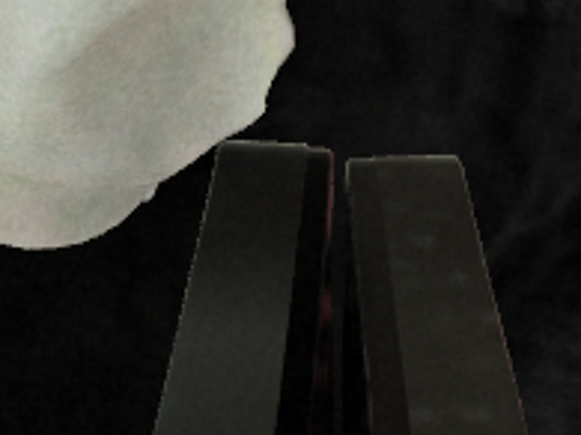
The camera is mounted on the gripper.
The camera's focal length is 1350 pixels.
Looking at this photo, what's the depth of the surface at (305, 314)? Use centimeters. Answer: 6.6 cm.
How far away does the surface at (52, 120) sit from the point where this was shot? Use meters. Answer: 0.249 m.
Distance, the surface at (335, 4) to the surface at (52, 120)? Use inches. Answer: 2.7 in.
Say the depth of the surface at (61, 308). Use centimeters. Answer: 31.5 cm.
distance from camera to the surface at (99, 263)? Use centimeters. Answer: 31.0 cm.
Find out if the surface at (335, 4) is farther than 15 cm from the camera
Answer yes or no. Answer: Yes.
